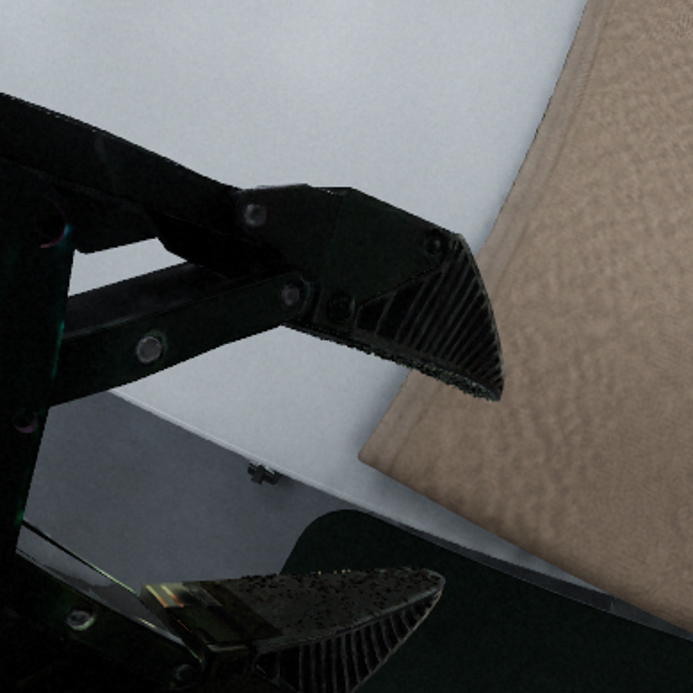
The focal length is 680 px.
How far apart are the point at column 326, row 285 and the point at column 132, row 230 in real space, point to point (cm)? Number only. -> 3.4
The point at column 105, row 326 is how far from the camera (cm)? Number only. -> 8.9
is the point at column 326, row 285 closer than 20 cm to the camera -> yep
